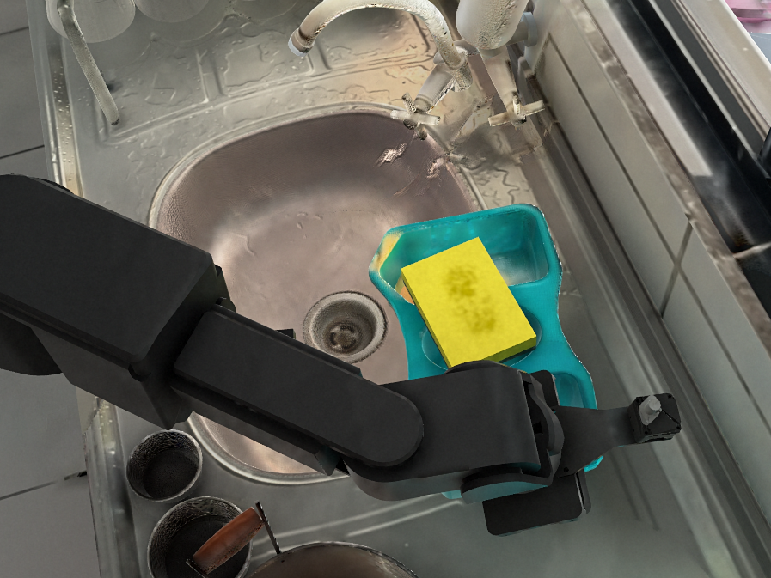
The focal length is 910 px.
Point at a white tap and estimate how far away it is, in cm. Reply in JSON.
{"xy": [453, 68], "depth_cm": 87.9}
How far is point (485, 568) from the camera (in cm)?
73.3
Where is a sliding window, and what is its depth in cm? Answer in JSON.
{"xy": [692, 81], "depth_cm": 71.7}
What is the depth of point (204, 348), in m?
0.526
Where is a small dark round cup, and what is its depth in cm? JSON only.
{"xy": [159, 468], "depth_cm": 79.7}
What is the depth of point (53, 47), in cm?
107.4
